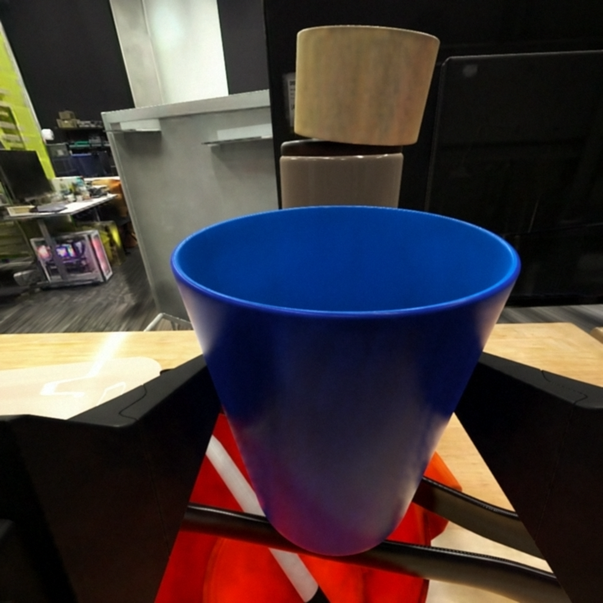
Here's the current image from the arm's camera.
Tell me the sideways distance I'd have to cover to line up with the beige tape roll. I need it in centimeters. Reply in plain English.
It comes to 1.4cm right.
I'd like the distance from the camera to the beige tape roll. I need it in centimeters. Reply in plain English.
12.3cm.
Seen from my wrist camera, is the beige tape roll above or below my line, and how far? I need it in centimeters. Reply in plain English.
Go 10.5cm up.
